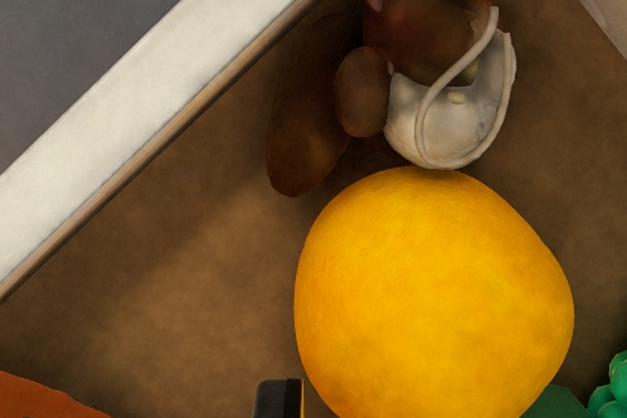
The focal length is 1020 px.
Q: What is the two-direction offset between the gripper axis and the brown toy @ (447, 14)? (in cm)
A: Left: 0.8 cm / up: 5.8 cm
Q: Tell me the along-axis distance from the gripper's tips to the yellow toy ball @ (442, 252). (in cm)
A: Approx. 3.8 cm
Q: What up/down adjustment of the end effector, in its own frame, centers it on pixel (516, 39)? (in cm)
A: Up: 4.9 cm
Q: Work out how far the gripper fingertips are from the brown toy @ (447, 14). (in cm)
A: Approx. 7.8 cm
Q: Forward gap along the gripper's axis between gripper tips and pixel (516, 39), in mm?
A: Approx. 91 mm
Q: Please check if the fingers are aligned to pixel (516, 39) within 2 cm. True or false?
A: False
